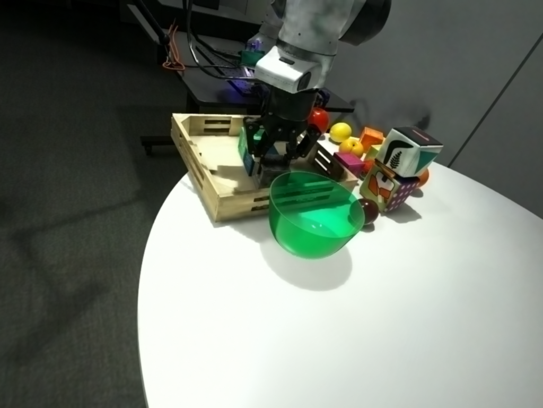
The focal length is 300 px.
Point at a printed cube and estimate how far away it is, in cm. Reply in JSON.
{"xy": [416, 151], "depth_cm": 54.4}
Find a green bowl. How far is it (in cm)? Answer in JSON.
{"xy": [330, 220], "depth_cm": 52.0}
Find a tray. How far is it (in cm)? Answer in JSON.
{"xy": [208, 158], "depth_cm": 61.7}
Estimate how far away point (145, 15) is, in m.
0.865
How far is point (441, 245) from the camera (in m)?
0.591
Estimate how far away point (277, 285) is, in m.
0.417
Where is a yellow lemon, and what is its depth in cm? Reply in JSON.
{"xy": [342, 132], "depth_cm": 81.8}
